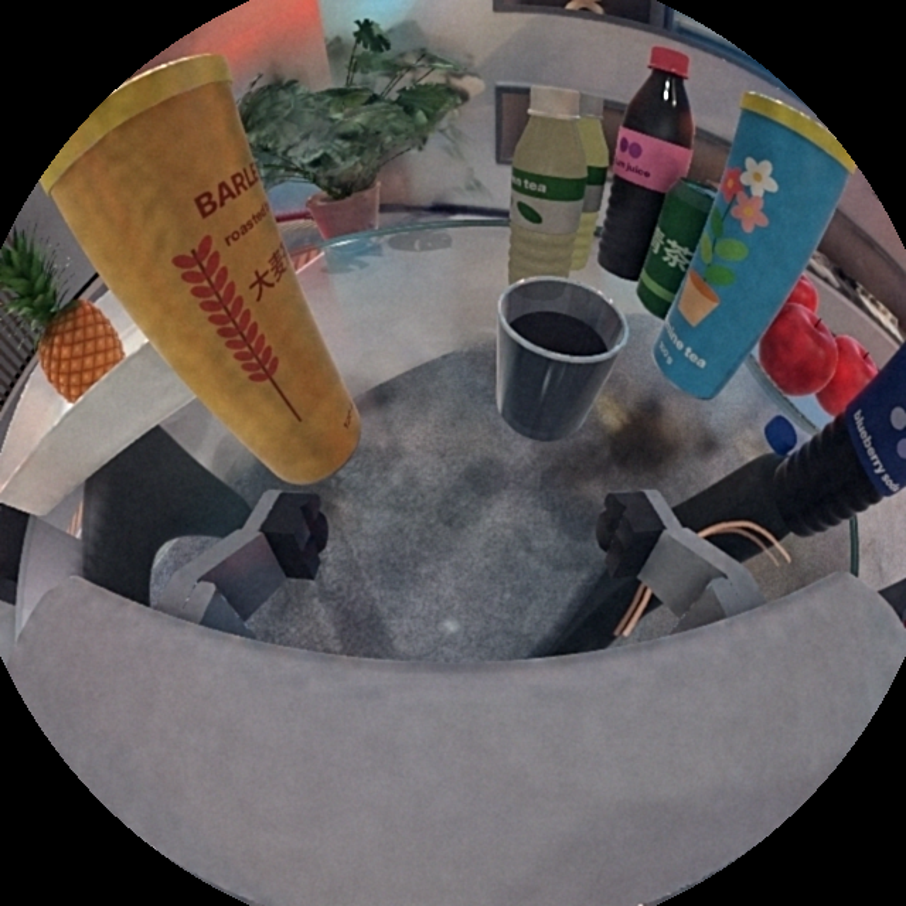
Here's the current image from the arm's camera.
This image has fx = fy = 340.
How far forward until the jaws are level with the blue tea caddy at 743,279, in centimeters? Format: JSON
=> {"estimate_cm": 8}
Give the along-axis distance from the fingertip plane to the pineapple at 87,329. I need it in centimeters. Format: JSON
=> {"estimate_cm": 14}
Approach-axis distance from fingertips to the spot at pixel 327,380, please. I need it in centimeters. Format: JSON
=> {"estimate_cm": 8}
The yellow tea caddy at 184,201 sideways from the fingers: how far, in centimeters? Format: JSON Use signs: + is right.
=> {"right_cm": -7}
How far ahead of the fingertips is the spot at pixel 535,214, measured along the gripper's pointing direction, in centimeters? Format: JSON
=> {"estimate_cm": 17}
